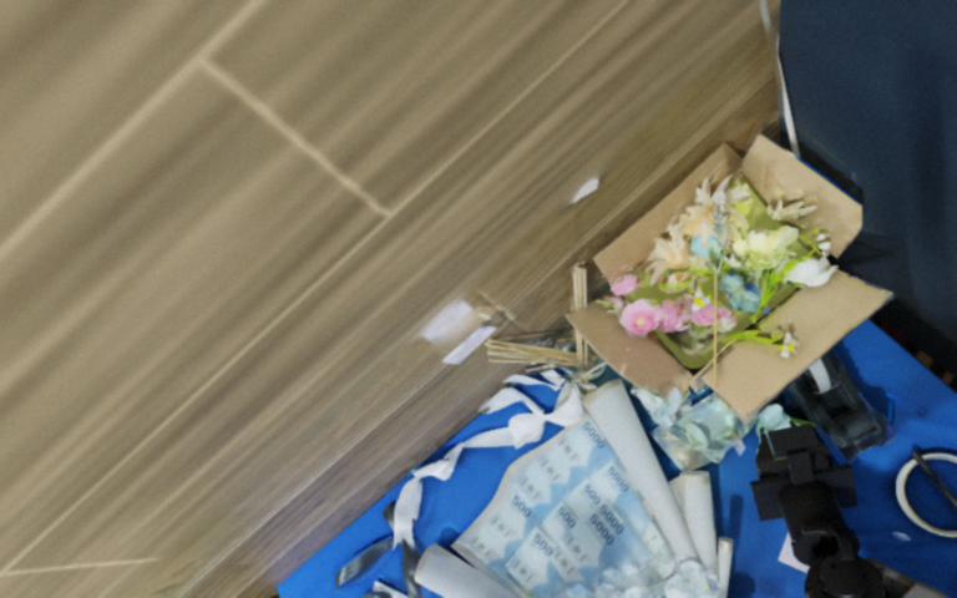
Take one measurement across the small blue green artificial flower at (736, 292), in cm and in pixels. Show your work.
True size ≈ 4.9 cm
Opposite edges: (720, 282), (757, 304)
Apparent size = √((757 − 720)² + (304 − 282)²) = 43 px
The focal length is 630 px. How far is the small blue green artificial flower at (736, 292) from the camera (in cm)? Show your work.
Depth = focal length × true size ÷ apparent size = 630 × 4.9 ÷ 43 = 71.8 cm
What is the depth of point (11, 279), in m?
0.348
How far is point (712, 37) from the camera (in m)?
0.582
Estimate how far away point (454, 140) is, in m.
0.476
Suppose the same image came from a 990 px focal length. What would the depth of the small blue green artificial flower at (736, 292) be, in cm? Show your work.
Depth = focal length × true size ÷ apparent size = 990 × 4.9 ÷ 43 = 112.8 cm
